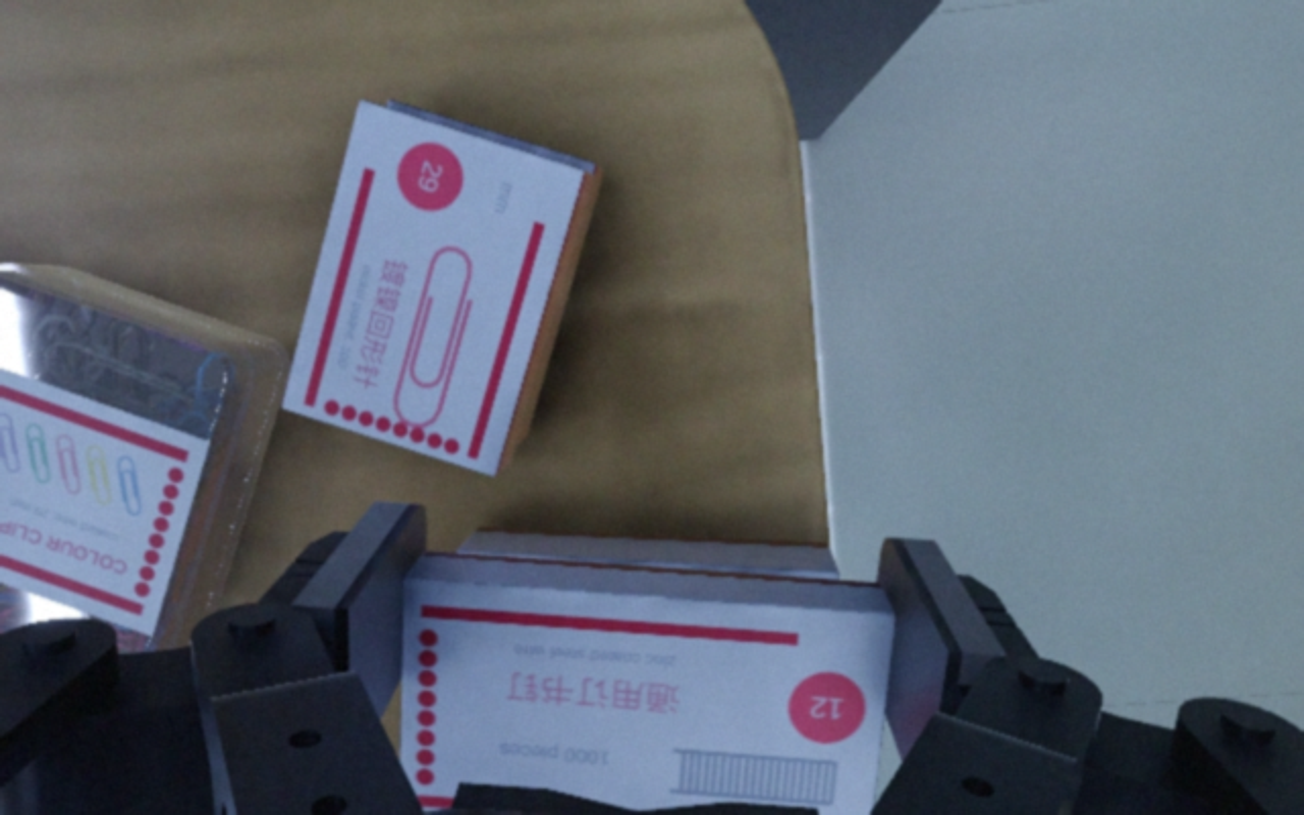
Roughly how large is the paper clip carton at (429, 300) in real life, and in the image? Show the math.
Real size: about 5.2 cm
Opposite edges: (387, 442), (478, 136)
Size in the image = sqrt((478 - 387)^2 + (442 - 136)^2) = 319 px
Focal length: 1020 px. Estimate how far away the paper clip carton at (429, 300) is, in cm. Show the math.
Distance from the camera = focal length * real size / size in the image = 1020 * 5.2 / 319 = 16.6 cm
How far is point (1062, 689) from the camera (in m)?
0.105
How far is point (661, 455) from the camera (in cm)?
19.6
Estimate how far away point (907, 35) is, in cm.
63.0
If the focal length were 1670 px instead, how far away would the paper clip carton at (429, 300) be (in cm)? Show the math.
Distance from the camera = focal length * real size / size in the image = 1670 * 5.2 / 319 = 27.2 cm
